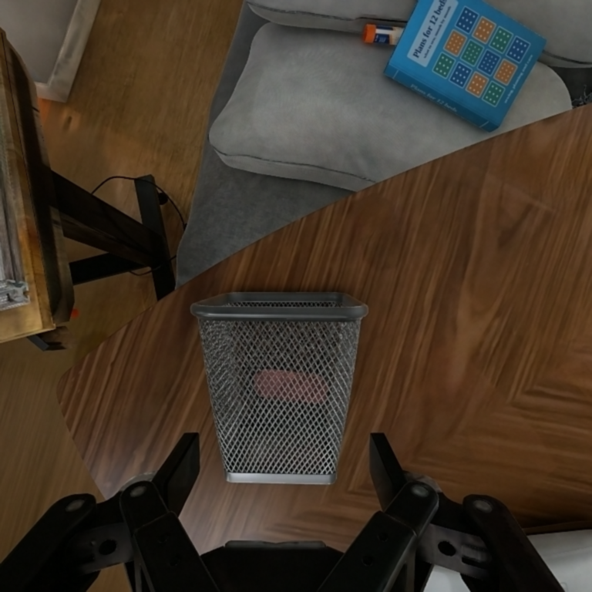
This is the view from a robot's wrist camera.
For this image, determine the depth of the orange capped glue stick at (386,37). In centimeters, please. About 59.9cm
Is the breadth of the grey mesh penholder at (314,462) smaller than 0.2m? Yes
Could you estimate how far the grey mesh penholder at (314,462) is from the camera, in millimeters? About 203mm
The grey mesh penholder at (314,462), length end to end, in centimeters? About 13.3cm
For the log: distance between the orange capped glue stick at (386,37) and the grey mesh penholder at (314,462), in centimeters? About 74.8cm
